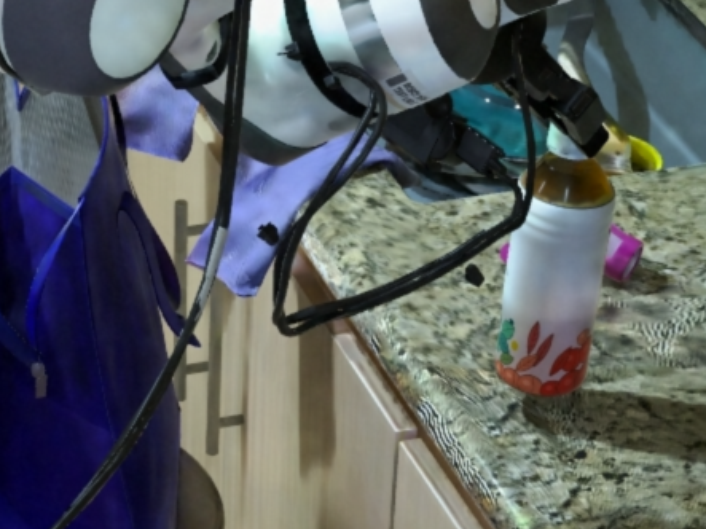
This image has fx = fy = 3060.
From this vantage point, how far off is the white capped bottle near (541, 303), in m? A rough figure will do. 2.1 m
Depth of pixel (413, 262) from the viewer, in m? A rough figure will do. 2.3 m
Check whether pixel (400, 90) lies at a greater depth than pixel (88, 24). yes
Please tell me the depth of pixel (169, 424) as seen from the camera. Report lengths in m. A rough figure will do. 2.2 m
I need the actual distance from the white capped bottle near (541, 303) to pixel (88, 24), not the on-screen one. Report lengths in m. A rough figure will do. 0.8 m
